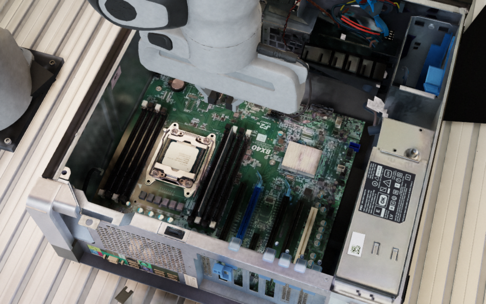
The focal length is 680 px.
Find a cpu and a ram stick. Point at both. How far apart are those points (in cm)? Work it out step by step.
Cpu: pixel (178, 159), depth ~ 92.9 cm
Ram stick: pixel (219, 162), depth ~ 90.3 cm
Offset in the image plane ~ 5.7 cm
Depth offset = 92.9 - 90.3 = 2.6 cm
Distance = sqrt(offset in the image plane**2 + depth offset**2) = sqrt(5.7**2 + 2.6**2) = 6.3 cm
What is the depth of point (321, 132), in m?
0.960
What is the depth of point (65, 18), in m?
1.093
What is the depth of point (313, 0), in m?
0.949
